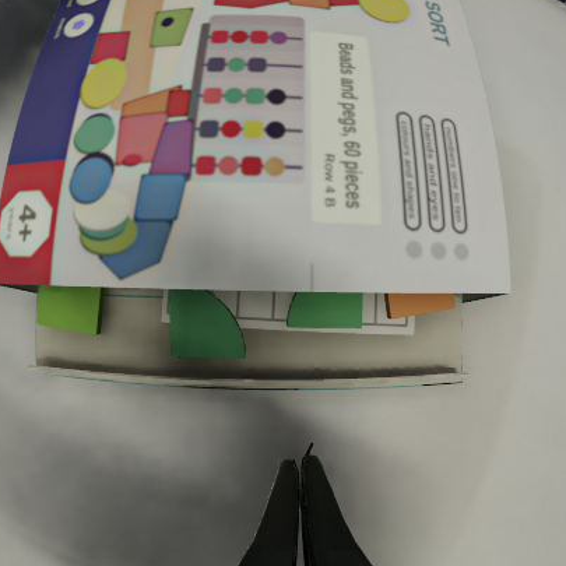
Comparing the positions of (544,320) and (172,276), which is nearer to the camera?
(172,276)

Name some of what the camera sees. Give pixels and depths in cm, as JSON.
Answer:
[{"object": "green quarter circle tile", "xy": [193, 326], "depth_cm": 12.3}]

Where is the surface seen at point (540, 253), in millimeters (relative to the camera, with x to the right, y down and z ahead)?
(114, -13, 145)

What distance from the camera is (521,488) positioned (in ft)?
0.443

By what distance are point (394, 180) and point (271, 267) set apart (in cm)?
4.5

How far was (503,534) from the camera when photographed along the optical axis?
13.2cm

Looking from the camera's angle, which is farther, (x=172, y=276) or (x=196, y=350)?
(x=196, y=350)

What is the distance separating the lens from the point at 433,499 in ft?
0.434

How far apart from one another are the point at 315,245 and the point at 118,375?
74 mm

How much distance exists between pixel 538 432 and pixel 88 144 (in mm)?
209

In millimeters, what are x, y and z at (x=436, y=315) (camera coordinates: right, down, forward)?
(58, 12, 139)

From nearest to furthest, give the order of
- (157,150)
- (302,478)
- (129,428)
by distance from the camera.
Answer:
(302,478) < (157,150) < (129,428)

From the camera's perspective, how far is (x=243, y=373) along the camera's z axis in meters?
0.131

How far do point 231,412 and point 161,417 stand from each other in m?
0.026

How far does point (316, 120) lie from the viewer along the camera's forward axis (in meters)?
0.109

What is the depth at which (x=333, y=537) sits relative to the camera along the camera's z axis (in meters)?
0.062

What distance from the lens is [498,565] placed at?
131 millimetres

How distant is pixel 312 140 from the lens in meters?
0.108
